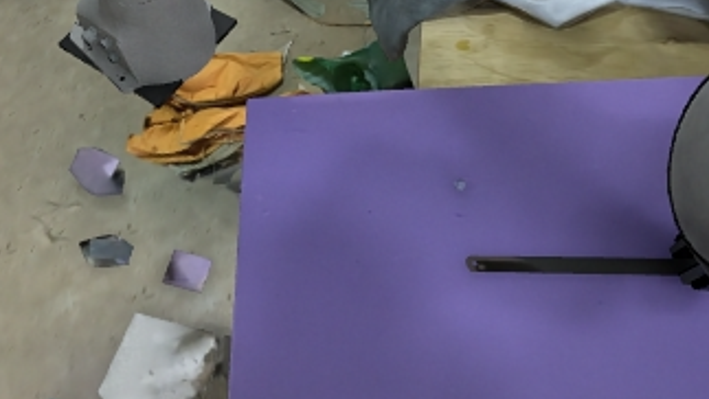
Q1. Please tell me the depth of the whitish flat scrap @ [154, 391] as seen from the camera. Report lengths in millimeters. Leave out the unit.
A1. 1205

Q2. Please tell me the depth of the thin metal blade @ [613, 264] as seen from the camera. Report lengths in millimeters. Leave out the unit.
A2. 480

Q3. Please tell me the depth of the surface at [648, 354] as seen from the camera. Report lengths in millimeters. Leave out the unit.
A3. 459

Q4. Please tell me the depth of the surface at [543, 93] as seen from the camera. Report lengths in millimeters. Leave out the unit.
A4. 543

